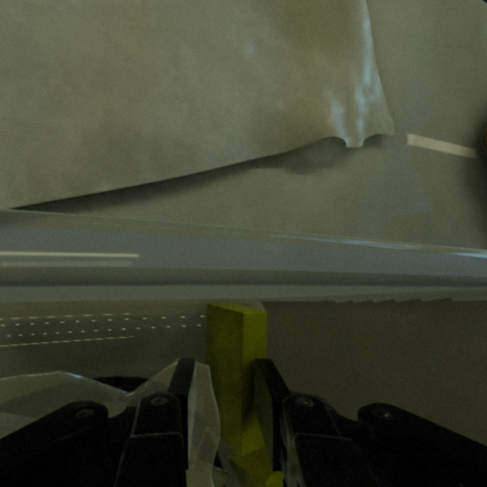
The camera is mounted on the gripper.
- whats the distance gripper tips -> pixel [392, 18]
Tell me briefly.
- Distance from the fingertips to pixel [392, 18]: 29.1 cm.
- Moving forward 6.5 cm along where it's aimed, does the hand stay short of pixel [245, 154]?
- No.
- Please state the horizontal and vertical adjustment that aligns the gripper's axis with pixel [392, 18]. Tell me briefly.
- The gripper should go 13.6 cm right and 24.1 cm up.
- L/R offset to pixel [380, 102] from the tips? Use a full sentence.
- The side-to-side move that centers the gripper on pixel [380, 102] is 11.4 cm right.
